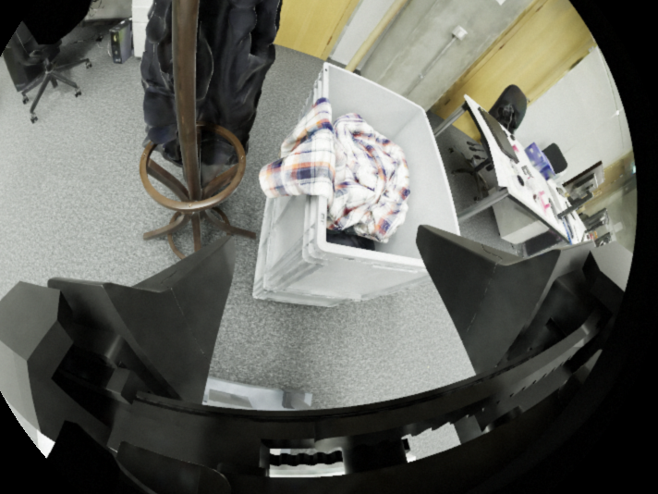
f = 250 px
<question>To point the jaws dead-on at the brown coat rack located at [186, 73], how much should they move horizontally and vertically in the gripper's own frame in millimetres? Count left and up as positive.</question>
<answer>202, 147</answer>
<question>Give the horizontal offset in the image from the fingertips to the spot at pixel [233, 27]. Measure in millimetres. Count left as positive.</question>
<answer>132</answer>
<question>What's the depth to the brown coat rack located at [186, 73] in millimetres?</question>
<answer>314</answer>
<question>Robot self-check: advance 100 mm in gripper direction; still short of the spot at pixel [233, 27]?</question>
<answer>yes</answer>
